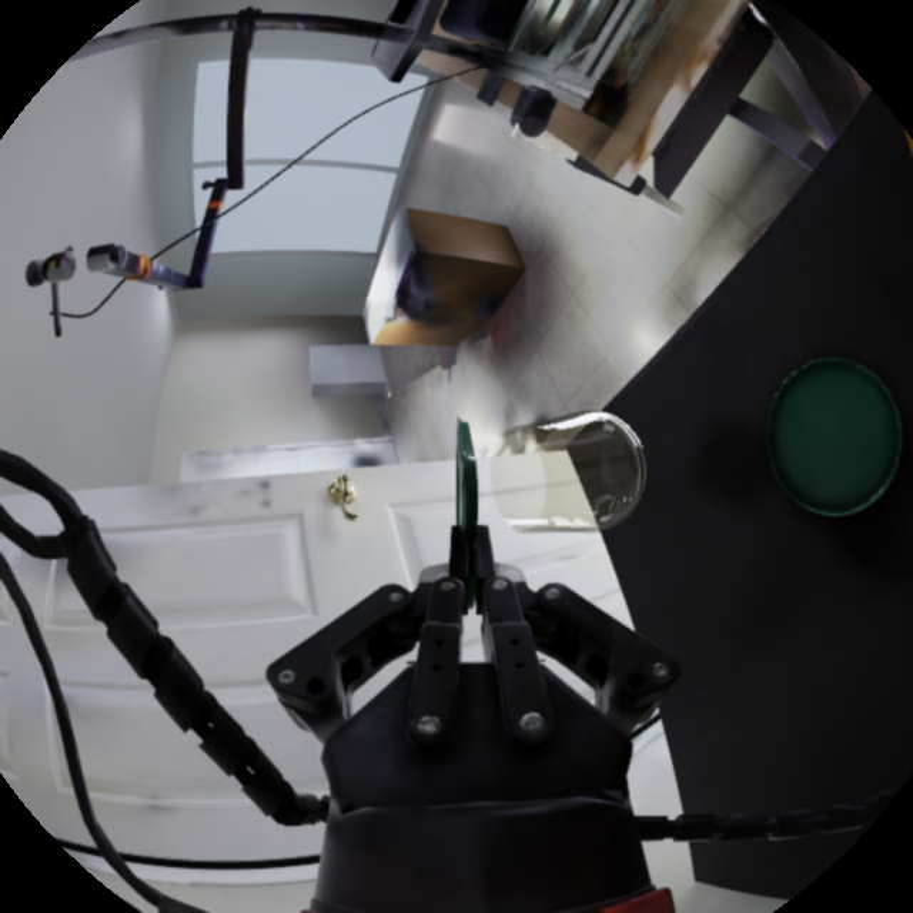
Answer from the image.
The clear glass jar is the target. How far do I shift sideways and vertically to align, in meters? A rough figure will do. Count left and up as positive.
[-0.07, +0.00]
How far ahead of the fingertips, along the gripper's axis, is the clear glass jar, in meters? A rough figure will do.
0.05
